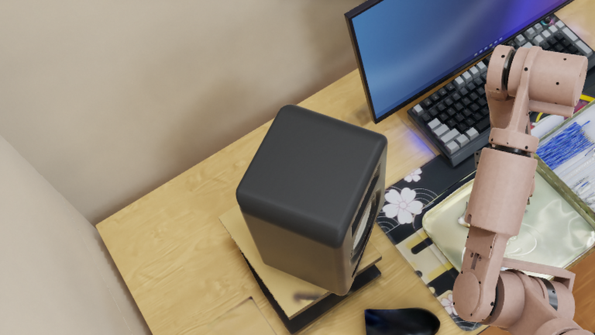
* **camera-to-pen barrel at pixel (560,175) distance (metres):** 1.21
* **direct distance the pen barrel at pixel (560,175)–point (40,247) (metres):** 0.91
* **camera distance point (255,99) minus point (40,247) (metres):** 0.49
* **point (211,12) distance from point (227,122) (metres):** 0.31
* **distance between point (555,140) and point (255,99) (metres):** 0.59
* **closest between point (211,12) and point (555,140):** point (211,12)
* **point (487,22) distance from viewpoint (metres):** 1.20
* **camera range to point (246,84) (metres):** 1.26
